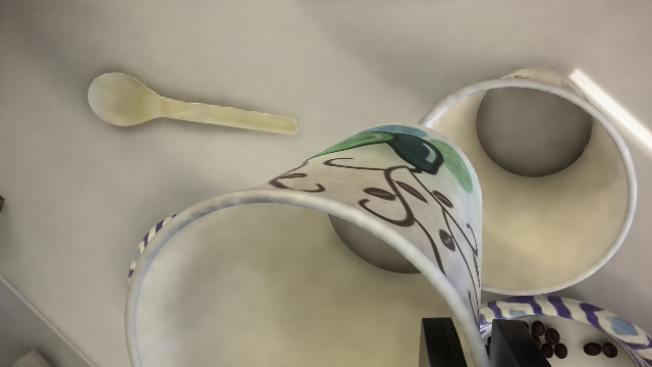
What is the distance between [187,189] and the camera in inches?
17.75

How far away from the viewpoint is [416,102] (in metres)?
0.375

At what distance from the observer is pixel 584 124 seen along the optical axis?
0.341 m

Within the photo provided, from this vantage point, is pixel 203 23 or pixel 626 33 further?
pixel 203 23

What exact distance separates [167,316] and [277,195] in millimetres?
60

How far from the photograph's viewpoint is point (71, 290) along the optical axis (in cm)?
52.2

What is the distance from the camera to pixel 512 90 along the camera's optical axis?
348 millimetres

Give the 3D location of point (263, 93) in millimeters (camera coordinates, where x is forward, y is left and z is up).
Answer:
(407, 38, 55)

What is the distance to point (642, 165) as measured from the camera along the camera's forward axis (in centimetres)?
34.3

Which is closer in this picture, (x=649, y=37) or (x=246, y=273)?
(x=246, y=273)

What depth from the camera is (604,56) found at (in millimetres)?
333

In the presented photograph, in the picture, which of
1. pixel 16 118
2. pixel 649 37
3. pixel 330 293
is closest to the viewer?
pixel 330 293

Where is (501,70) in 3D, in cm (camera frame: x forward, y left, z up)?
(35.3, -9.3, 6.0)

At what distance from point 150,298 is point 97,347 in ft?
1.337

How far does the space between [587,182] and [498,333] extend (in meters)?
0.183

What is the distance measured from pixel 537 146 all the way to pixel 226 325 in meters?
0.220

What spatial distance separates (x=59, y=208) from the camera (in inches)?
19.65
